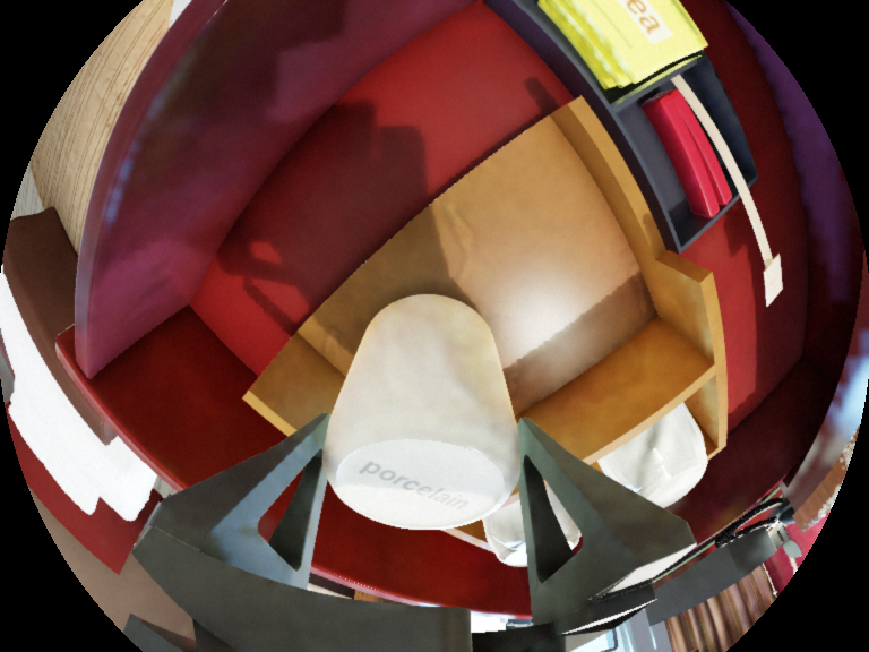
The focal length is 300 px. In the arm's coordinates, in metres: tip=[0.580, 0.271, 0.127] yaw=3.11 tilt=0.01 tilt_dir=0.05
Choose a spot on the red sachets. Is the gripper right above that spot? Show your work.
Red sachets: at (683, 154)
Where the gripper would land: (429, 343)
Error right in the image ~ 0.132 m
Error up in the image ~ 0.129 m
Image right, in the arm's axes = (cos(yaw), sin(yaw)) = (cos(3.11), sin(3.11)) = (-1.000, 0.032)
Image up, in the arm's axes = (-sin(yaw), cos(yaw)) = (-0.032, -1.000)
Move = error right * image right + error up * image up = 0.132 * (-1.000, 0.032) + 0.129 * (-0.032, -1.000) = (-0.136, -0.125) m
Target = tip + move = (0.580, 0.271) + (-0.136, -0.125) = (0.444, 0.146) m
Distance to move = sqrt((-0.136)**2 + (-0.125)**2) = 0.185 m
Lined up (within 0.02 m)? 0.185 >= 0.02, so no
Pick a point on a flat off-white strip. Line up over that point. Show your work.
Flat off-white strip: at (769, 273)
Where the gripper would land: (429, 343)
Error right in the image ~ 0.224 m
Error up in the image ~ 0.079 m
Image right, in the arm's axes = (cos(yaw), sin(yaw)) = (cos(3.11), sin(3.11)) = (-1.000, 0.032)
Image up, in the arm's axes = (-sin(yaw), cos(yaw)) = (-0.032, -1.000)
Move = error right * image right + error up * image up = 0.224 * (-1.000, 0.032) + 0.079 * (-0.032, -1.000) = (-0.227, -0.072) m
Target = tip + move = (0.580, 0.271) + (-0.227, -0.072) = (0.353, 0.199) m
Distance to move = sqrt((-0.227)**2 + (-0.072)**2) = 0.238 m
Lined up before the move (within 0.02 m)? 0.238 >= 0.02, so no
